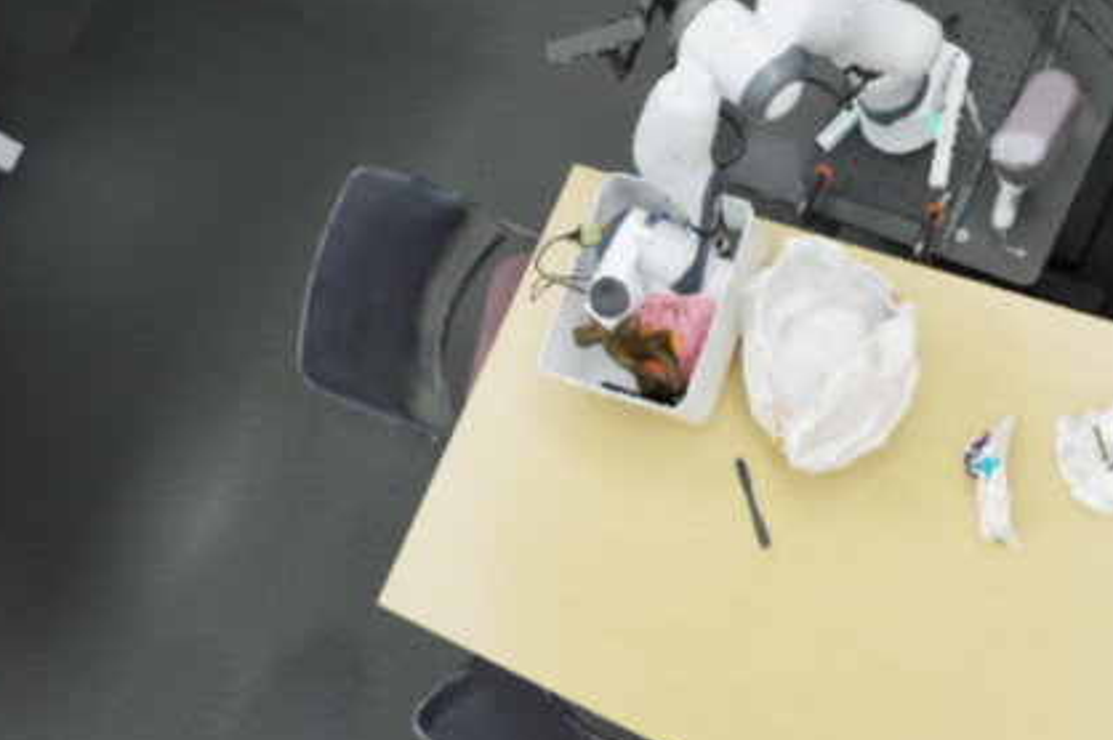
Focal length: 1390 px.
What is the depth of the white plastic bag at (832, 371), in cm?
227.6
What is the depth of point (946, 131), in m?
2.42
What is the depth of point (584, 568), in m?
2.43
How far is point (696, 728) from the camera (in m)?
2.28
